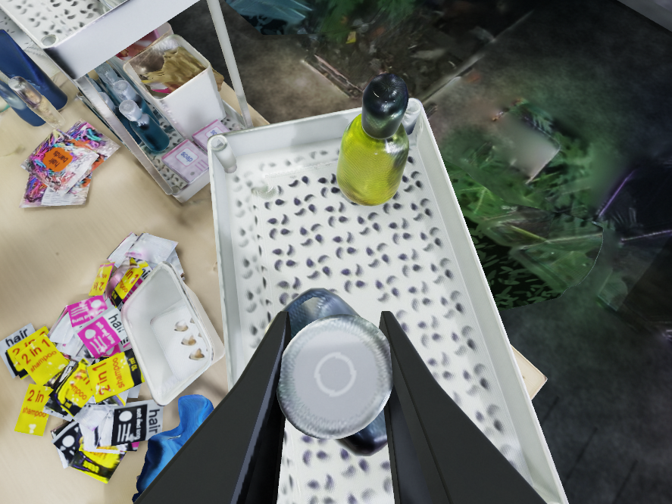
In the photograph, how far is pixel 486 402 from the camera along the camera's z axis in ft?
0.716

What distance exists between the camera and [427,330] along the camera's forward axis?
233 millimetres

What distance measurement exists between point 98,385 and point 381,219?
0.404 metres

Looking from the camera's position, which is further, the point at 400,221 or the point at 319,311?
the point at 400,221

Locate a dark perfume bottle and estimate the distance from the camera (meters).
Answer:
(355, 379), 0.092 meters

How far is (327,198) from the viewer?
0.265 meters

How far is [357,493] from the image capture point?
0.666 feet

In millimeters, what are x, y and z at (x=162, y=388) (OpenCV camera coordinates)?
(-213, 167, 411)

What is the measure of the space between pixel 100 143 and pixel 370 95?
1.850 feet

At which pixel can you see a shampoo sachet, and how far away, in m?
[107, 464], 0.414 m

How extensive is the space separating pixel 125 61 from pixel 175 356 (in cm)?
42.6

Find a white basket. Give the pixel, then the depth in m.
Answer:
[173,79], 0.493 m

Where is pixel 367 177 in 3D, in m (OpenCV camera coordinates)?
(0.021, -0.050, 0.221)

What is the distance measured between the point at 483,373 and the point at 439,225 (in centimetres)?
10.7

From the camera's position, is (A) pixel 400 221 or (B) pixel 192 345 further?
(B) pixel 192 345

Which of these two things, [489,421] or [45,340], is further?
[45,340]

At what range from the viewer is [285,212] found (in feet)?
0.860

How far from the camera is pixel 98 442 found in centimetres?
41.0

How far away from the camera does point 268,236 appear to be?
10.07 inches

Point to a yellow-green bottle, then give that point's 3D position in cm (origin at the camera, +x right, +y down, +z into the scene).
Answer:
(374, 180), at (2.6, -4.8, 22.3)

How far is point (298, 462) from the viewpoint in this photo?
20.9cm

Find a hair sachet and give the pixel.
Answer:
(23, 335)
